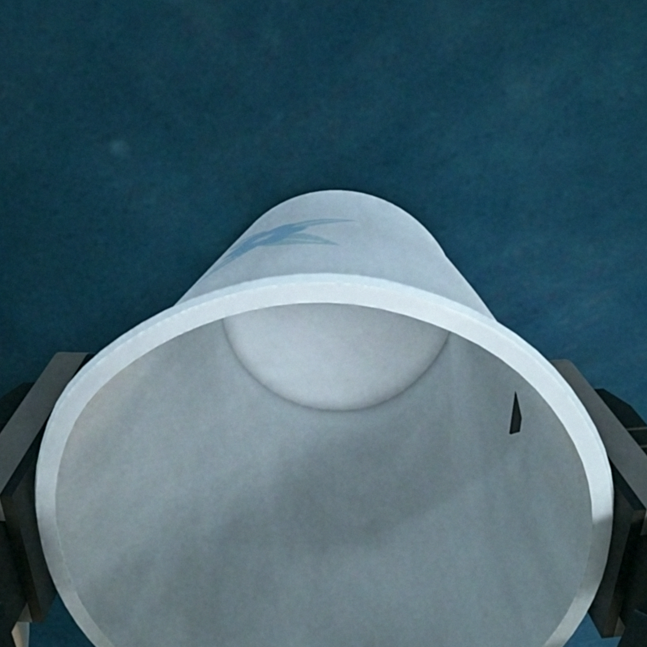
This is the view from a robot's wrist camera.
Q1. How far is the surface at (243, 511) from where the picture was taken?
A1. 14 cm or so.

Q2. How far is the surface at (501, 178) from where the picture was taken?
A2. 19 cm or so.

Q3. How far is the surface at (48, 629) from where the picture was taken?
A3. 26 cm or so.

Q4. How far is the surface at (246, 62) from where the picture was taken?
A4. 17 cm or so.

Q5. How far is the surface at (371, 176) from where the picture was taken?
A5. 19 cm or so.

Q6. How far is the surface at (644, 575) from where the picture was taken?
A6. 9 cm or so.

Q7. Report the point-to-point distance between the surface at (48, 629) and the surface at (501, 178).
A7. Just about 21 cm.

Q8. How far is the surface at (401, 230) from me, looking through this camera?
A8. Depth: 13 cm.

